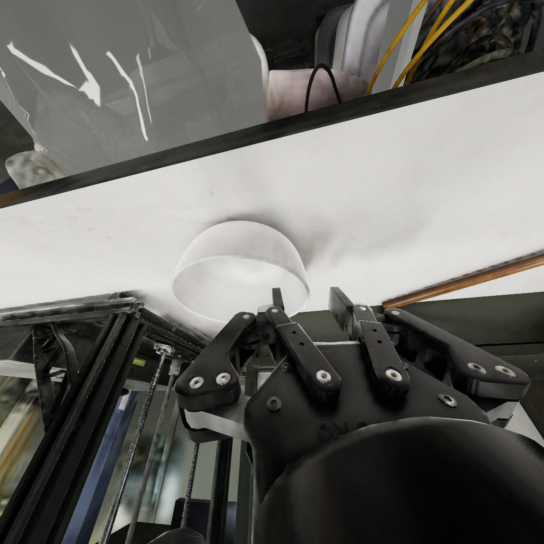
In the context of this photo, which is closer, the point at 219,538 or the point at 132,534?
the point at 132,534

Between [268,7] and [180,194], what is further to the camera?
[268,7]

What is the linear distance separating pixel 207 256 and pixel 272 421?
0.092m

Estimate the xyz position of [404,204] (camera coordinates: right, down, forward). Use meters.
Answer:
(0.103, -0.052, 0.145)

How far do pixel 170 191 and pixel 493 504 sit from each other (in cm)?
17.6

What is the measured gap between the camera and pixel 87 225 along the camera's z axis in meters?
0.160

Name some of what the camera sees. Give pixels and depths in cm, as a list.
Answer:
- wooden spoon (495,273): 20.2 cm

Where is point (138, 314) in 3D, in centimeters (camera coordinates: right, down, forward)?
(-16.9, 5.4, 23.7)

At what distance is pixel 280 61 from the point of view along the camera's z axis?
2.200 ft

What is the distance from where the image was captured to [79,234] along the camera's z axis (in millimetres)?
168

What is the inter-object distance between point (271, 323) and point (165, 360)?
460 millimetres

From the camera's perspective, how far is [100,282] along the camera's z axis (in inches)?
9.07

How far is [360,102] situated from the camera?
111 mm

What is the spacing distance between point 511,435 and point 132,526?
17.57 inches

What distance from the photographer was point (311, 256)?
0.193 meters

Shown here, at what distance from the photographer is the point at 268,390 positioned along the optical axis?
7.1 cm

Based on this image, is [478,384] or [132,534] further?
[132,534]

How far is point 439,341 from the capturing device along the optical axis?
0.092 metres
